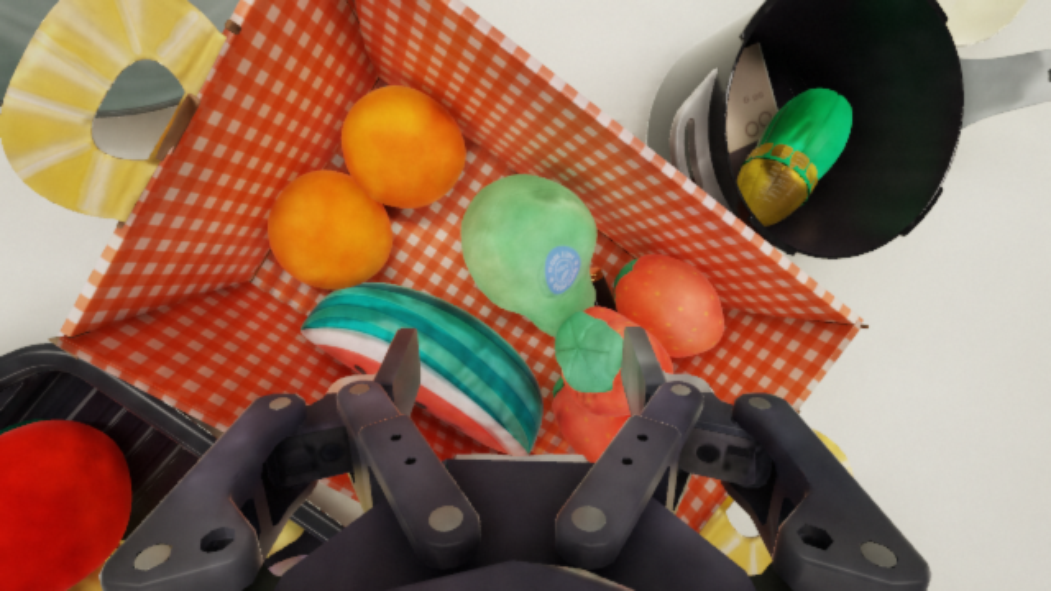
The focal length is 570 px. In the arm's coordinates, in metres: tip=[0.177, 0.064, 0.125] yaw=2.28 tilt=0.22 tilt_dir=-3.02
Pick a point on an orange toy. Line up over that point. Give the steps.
Orange toy: pixel (406, 137)
Where the gripper would land: (506, 308)
Offset right in the picture ≈ -0.041 m
Offset up in the picture ≈ 0.075 m
Picture right, in the arm's axes = (cos(yaw), sin(yaw)) = (cos(2.28), sin(2.28)) = (-0.651, 0.759)
Picture up, in the arm's axes = (-sin(yaw), cos(yaw)) = (-0.759, -0.651)
Move = offset right · picture right + offset up · picture up = -0.041 · (-0.651, 0.759) + 0.075 · (-0.759, -0.651) = (-0.030, -0.080) m
New position = tip + move = (0.177, 0.064) + (-0.030, -0.080) = (0.147, -0.016) m
Length of the move = √((-0.030)² + (-0.080)²) = 0.085 m
Already lined up (within 0.02 m)? 0.085 ≥ 0.02, so no
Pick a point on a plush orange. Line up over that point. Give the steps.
Plush orange: pixel (304, 215)
Where the gripper would land: (506, 308)
Offset right in the picture ≈ -0.088 m
Offset up in the picture ≈ 0.041 m
Picture right, in the arm's axes = (cos(yaw), sin(yaw)) = (cos(2.28), sin(2.28)) = (-0.651, 0.759)
Picture up, in the arm's axes = (-sin(yaw), cos(yaw)) = (-0.759, -0.651)
Move = offset right · picture right + offset up · picture up = -0.088 · (-0.651, 0.759) + 0.041 · (-0.759, -0.651) = (0.026, -0.093) m
New position = tip + move = (0.177, 0.064) + (0.026, -0.093) = (0.203, -0.029) m
Length of the move = √(0.026² + (-0.093)²) = 0.097 m
Already lined up (within 0.02 m)? 0.097 ≥ 0.02, so no
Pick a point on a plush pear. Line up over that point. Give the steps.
Plush pear: pixel (501, 237)
Where the gripper would land: (506, 308)
Offset right in the picture ≈ -0.002 m
Offset up in the picture ≈ 0.033 m
Picture right, in the arm's axes = (cos(yaw), sin(yaw)) = (cos(2.28), sin(2.28)) = (-0.651, 0.759)
Picture up, in the arm's axes = (-sin(yaw), cos(yaw)) = (-0.759, -0.651)
Move = offset right · picture right + offset up · picture up = -0.002 · (-0.651, 0.759) + 0.033 · (-0.759, -0.651) = (-0.024, -0.023) m
New position = tip + move = (0.177, 0.064) + (-0.024, -0.023) = (0.153, 0.041) m
Length of the move = √((-0.024)² + (-0.023)²) = 0.033 m
Already lined up (within 0.02 m)? 0.033 ≥ 0.02, so no
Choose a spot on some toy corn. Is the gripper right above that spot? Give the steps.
Toy corn: pixel (813, 114)
Where the gripper would land: (506, 308)
Offset right in the picture ≈ 0.149 m
Offset up in the picture ≈ 0.088 m
Picture right, in the arm's axes = (cos(yaw), sin(yaw)) = (cos(2.28), sin(2.28)) = (-0.651, 0.759)
Picture up, in the arm's axes = (-sin(yaw), cos(yaw)) = (-0.759, -0.651)
Move = offset right · picture right + offset up · picture up = 0.149 · (-0.651, 0.759) + 0.088 · (-0.759, -0.651) = (-0.164, 0.056) m
New position = tip + move = (0.177, 0.064) + (-0.164, 0.056) = (0.013, 0.120) m
Length of the move = √((-0.164)² + 0.056²) = 0.173 m
Lined up (within 0.02 m)? 0.173 ≥ 0.02, so no
